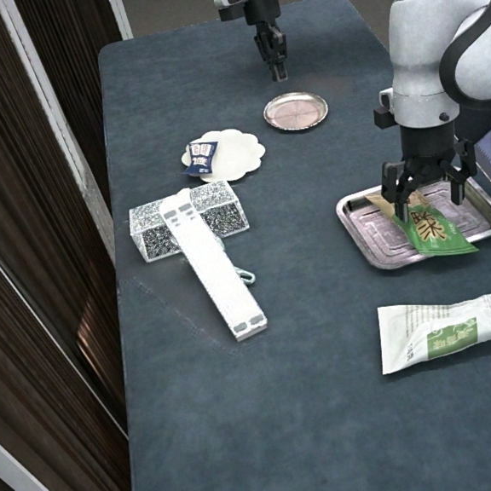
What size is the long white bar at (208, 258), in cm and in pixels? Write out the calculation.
Real span ~ 26.6 cm
Edges: (171, 196), (253, 334)
Span in pixels = sqrt((253 - 171)**2 + (334 - 196)**2) = 161 px
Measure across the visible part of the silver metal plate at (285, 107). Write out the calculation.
Real span ~ 13.4 cm
Edges: (264, 111), (327, 111)
Span in pixels = 327 - 264 = 63 px
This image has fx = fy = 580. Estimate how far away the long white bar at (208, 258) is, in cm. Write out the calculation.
Depth = focal length * real span / span in pixels = 580 * 26.6 / 161 = 95.8 cm
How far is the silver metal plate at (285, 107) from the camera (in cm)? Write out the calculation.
Depth = focal length * real span / span in pixels = 580 * 13.4 / 63 = 123.4 cm
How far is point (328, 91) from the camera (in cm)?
128.7
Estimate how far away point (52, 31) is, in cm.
170.9
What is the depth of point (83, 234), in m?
1.170
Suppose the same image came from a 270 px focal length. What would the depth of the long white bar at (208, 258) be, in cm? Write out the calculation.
Depth = focal length * real span / span in pixels = 270 * 26.6 / 161 = 44.6 cm
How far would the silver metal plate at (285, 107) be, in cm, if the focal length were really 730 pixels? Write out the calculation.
Depth = focal length * real span / span in pixels = 730 * 13.4 / 63 = 155.3 cm
